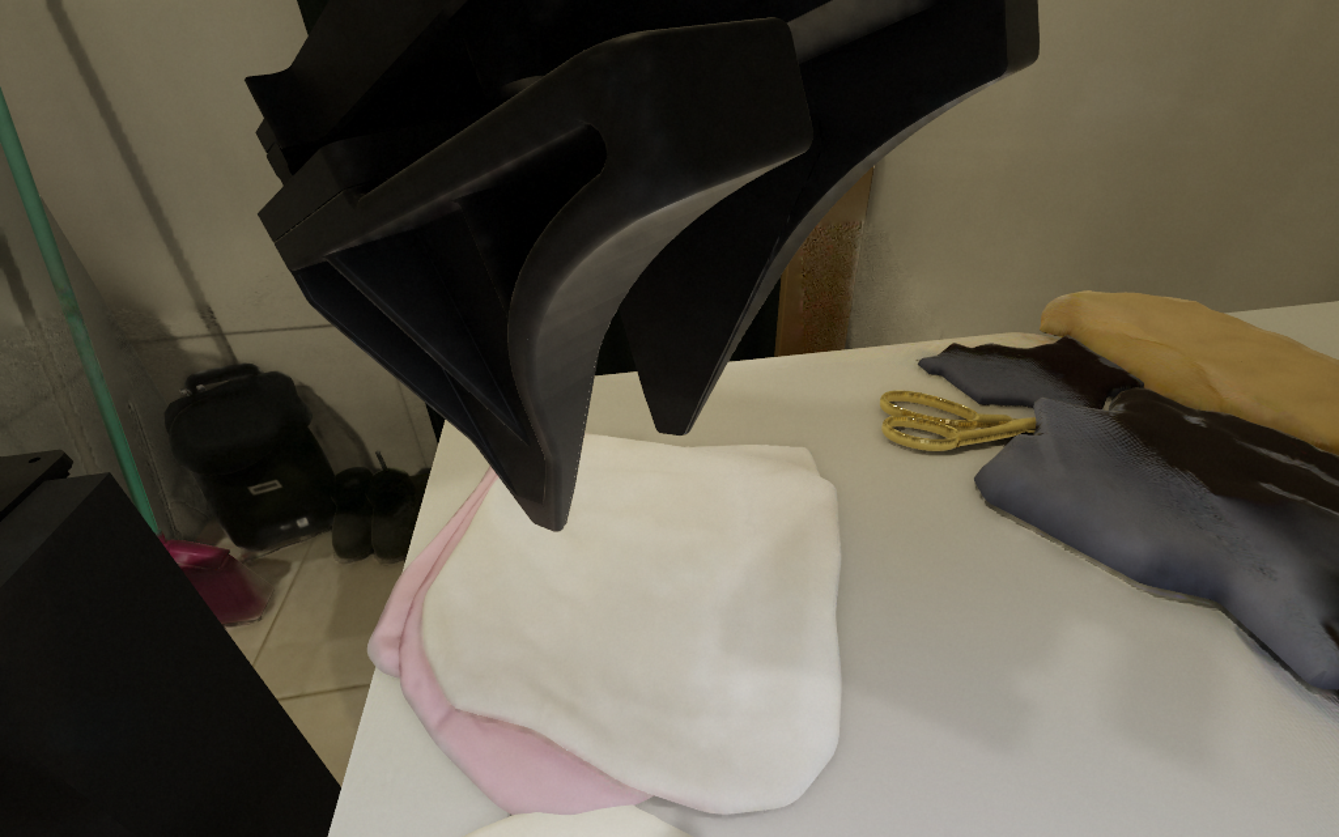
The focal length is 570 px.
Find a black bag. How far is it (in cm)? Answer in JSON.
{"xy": [242, 417], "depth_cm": 115.9}
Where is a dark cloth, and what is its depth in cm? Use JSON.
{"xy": [1272, 540], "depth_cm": 26.3}
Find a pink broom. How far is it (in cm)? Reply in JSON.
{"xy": [228, 603], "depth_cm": 112.8}
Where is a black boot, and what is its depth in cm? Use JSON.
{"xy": [394, 543], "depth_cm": 126.6}
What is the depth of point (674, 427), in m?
0.169
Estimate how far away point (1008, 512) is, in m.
0.304
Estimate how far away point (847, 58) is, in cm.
9.5
